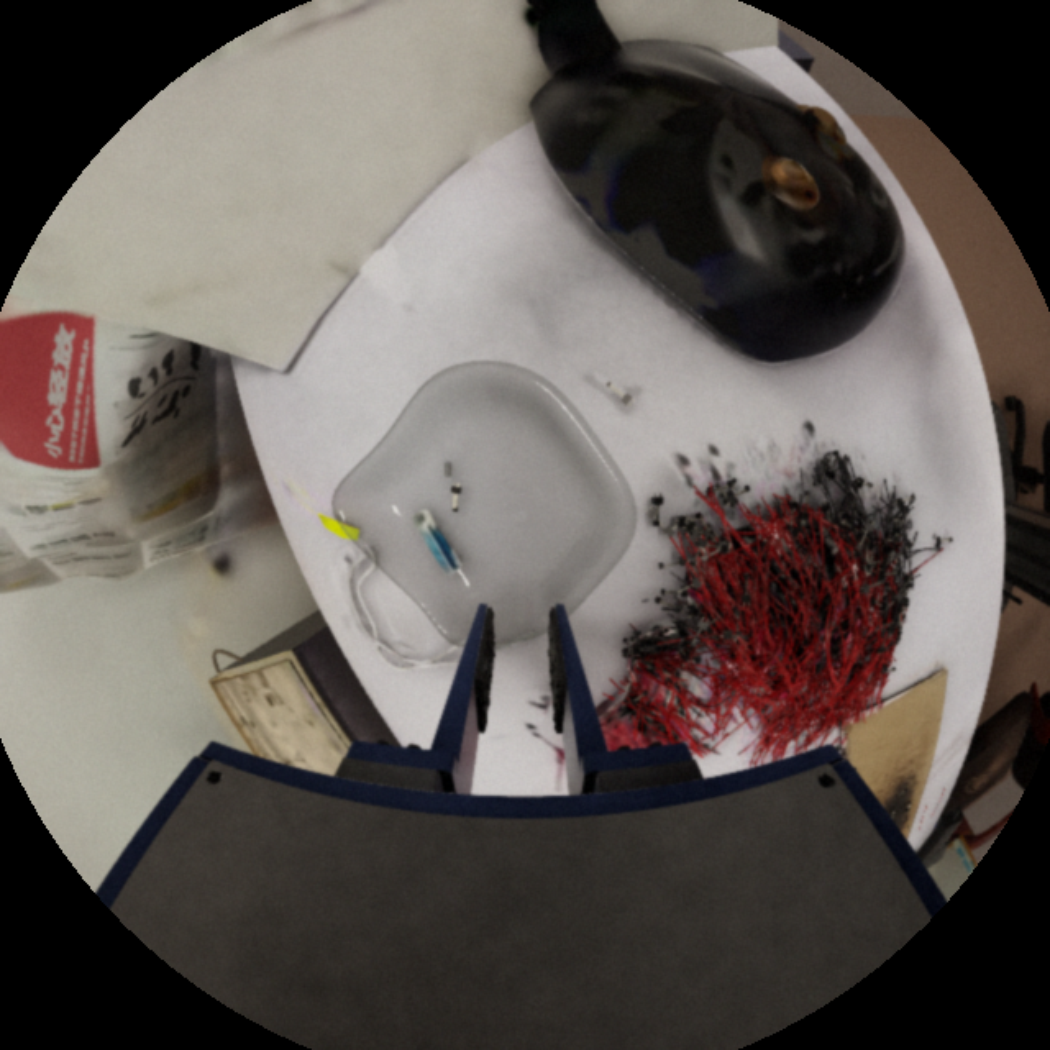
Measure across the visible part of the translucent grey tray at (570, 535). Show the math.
Actual span ≈ 15.0 cm
Opposite edges: (403, 410), (584, 600)
Span in the image = √((584 − 403)² + (600 − 410)²) = 262 px
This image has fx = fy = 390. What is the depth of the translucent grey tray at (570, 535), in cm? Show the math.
Distance from the camera = focal length × actual span ÷ span in the image = 390 × 15.0 ÷ 262 = 22.3 cm
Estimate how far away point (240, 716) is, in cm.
53.3
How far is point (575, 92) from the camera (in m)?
0.123
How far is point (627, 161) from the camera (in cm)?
13.5
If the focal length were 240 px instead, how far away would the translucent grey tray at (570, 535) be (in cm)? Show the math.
Distance from the camera = focal length × actual span ÷ span in the image = 240 × 15.0 ÷ 262 = 13.7 cm
